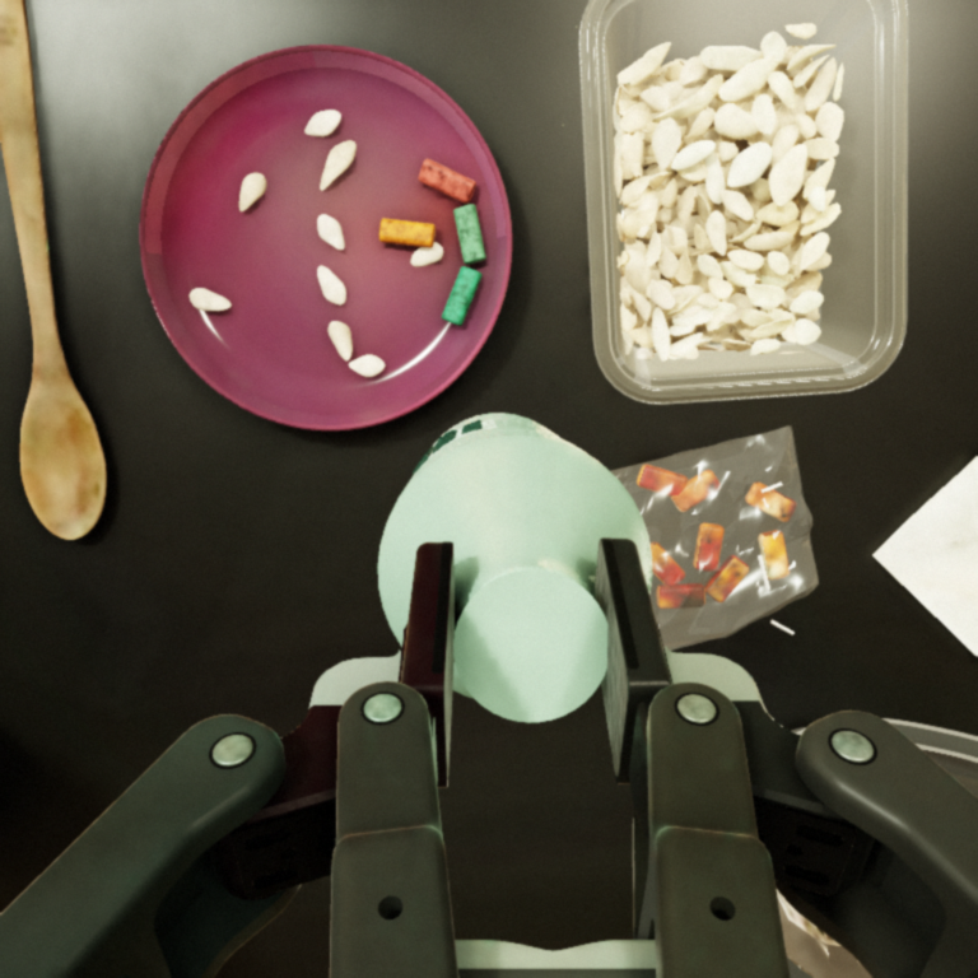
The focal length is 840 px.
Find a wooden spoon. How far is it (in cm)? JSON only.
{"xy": [51, 408], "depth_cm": 45.1}
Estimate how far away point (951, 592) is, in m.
0.461
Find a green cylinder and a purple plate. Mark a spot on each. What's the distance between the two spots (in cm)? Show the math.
Green cylinder: pixel (470, 279), depth ~ 43.2 cm
Purple plate: pixel (187, 198), depth ~ 43.6 cm
Difference in the image plane ~ 15.3 cm
Depth difference = 43.6 - 43.2 = 0.4 cm
Total distance = sqrt(difference in the image plane**2 + depth difference**2) = sqrt(15.3**2 + 0.4**2) = 15.3 cm
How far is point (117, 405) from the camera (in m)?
0.459
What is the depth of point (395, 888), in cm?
8.4
